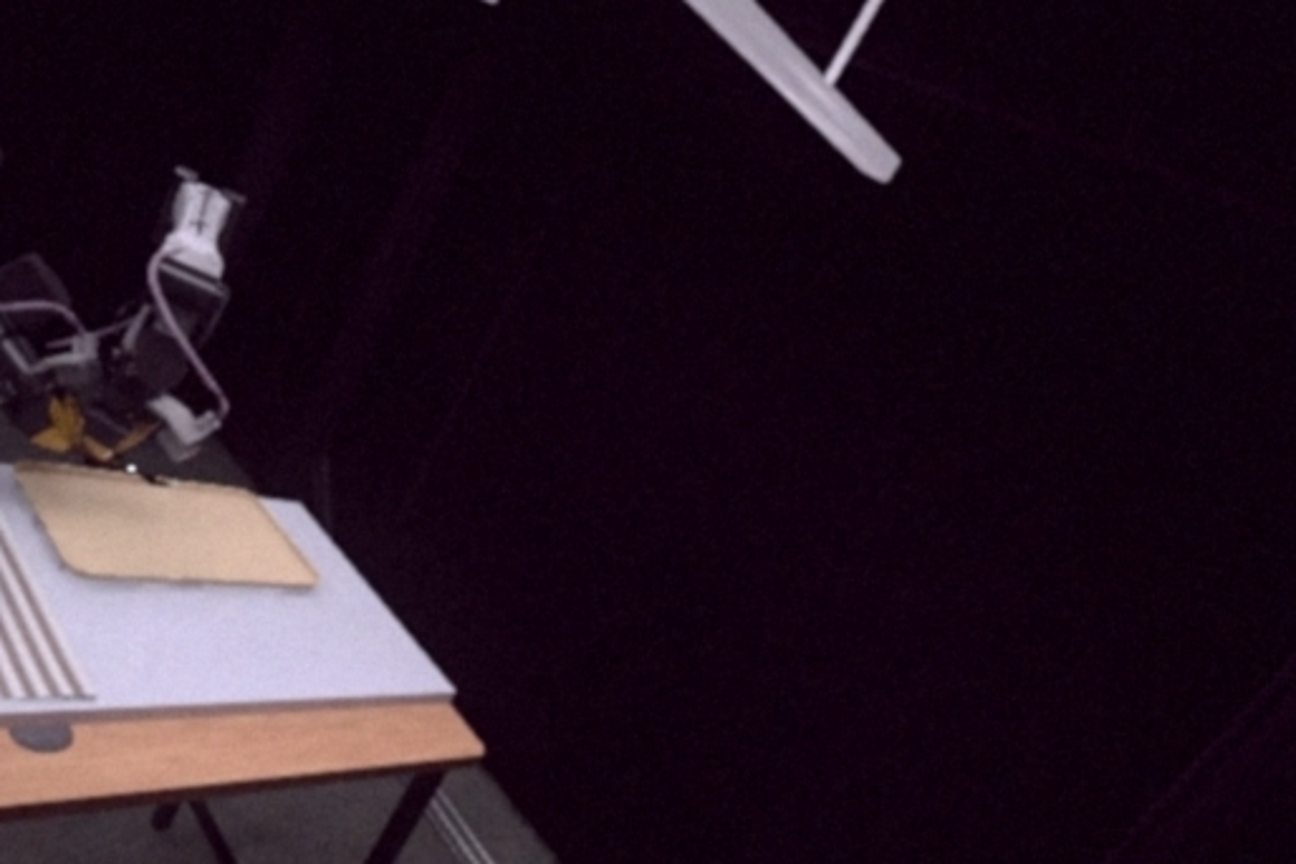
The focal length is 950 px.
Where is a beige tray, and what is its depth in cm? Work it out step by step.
Location: (117, 531)
Endpoints: (35, 516), (305, 554)
Apparent size = √((305 - 35)² + (554 - 516)²) = 273 px
Real size ≈ 38.5 cm
Depth = focal length × real size / apparent size = 950 × 38.5 / 273 = 134.0 cm
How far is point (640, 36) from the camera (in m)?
2.29
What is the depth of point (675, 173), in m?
2.19
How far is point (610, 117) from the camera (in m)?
2.31
